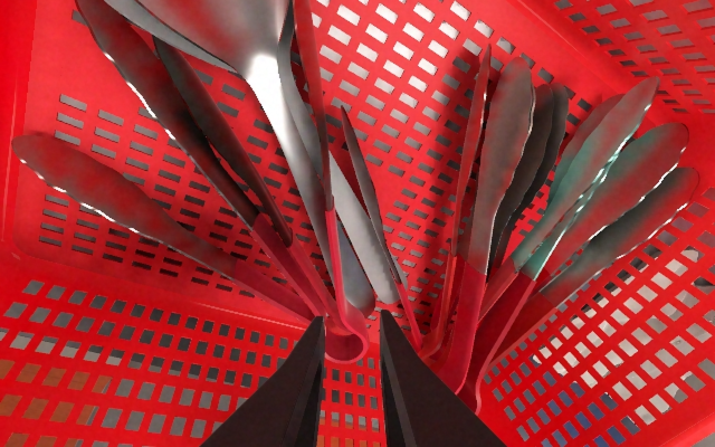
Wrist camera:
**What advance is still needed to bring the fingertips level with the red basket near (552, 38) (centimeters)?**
12

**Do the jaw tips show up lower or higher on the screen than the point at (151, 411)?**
higher

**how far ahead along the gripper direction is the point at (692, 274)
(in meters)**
0.07

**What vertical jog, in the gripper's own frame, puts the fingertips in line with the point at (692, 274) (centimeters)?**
down by 3

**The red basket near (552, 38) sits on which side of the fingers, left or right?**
right

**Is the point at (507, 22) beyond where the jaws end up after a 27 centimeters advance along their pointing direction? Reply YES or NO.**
NO

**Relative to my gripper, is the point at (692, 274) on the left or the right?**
right

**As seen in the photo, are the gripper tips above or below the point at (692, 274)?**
below

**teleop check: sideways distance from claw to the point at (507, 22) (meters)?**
right by 0.08

